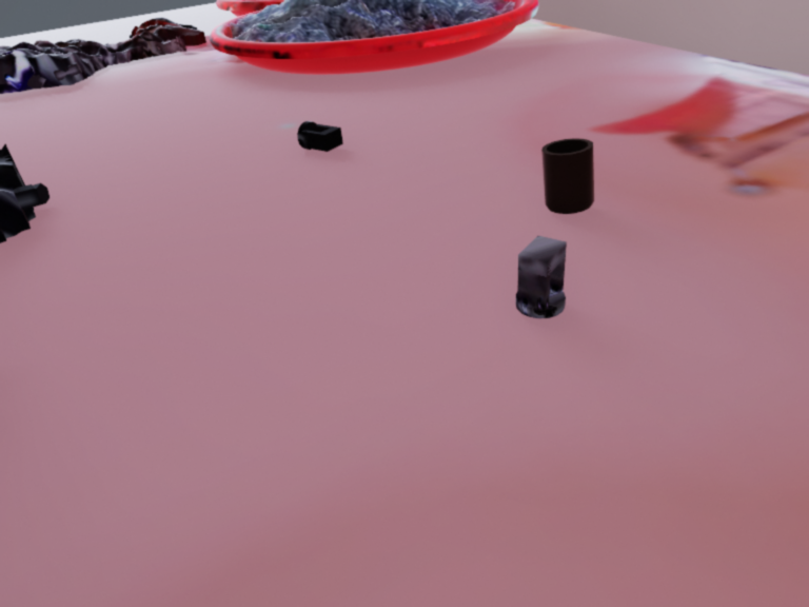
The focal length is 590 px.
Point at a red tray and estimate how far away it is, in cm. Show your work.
Position in the image: (396, 57)
Edges: (213, 48), (510, 32)
Size in pixels = √((510 − 213)² + (48 − 32)²) = 297 px
True size ≈ 18.8 cm
Depth = focal length × true size / size in pixels = 590 × 18.8 / 297 = 37.3 cm
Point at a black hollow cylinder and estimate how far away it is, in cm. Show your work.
Position in the image: (574, 175)
Edges: (566, 139), (570, 213)
Size in pixels = √((570 − 566)² + (213 − 139)²) = 74 px
True size ≈ 2.3 cm
Depth = focal length × true size / size in pixels = 590 × 2.3 / 74 = 18.3 cm
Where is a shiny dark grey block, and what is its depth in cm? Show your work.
Position in the image: (536, 260)
Edges: (540, 318), (541, 236)
Size in pixels = √((541 − 540)² + (318 − 236)²) = 82 px
True size ≈ 1.9 cm
Depth = focal length × true size / size in pixels = 590 × 1.9 / 82 = 13.7 cm
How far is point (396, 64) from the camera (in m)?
0.35
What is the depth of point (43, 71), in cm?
40.1
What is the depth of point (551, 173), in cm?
17.4
